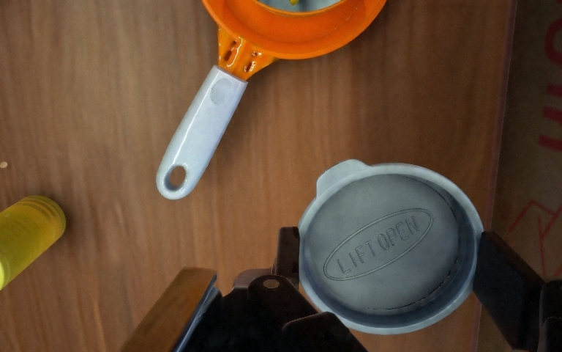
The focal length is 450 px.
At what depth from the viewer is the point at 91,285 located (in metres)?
0.270

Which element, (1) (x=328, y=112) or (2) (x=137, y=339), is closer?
(2) (x=137, y=339)

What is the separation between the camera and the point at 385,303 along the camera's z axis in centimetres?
17.4

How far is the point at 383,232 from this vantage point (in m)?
0.165

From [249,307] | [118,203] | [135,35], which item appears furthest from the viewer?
[118,203]

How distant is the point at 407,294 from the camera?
0.172m

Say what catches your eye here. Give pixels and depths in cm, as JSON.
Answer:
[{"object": "orange toy pan", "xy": [247, 32], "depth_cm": 21.5}, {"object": "metal container", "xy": [374, 226], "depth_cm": 16.4}]

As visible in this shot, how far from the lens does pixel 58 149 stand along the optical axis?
0.246 meters

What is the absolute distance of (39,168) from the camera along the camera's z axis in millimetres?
249

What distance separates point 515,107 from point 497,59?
0.054 m

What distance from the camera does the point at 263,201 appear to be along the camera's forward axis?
0.254 meters

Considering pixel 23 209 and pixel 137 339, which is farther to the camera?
pixel 23 209

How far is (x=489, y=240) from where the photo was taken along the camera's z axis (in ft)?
0.486

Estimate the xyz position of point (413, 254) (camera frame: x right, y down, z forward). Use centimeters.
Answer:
(4.8, 2.9, 16.7)

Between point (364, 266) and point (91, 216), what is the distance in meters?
0.164

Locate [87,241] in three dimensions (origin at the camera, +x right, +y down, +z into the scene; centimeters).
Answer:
(-11.1, 3.8, 26.2)

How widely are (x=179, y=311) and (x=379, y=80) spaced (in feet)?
0.563

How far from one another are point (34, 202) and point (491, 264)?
0.222 m
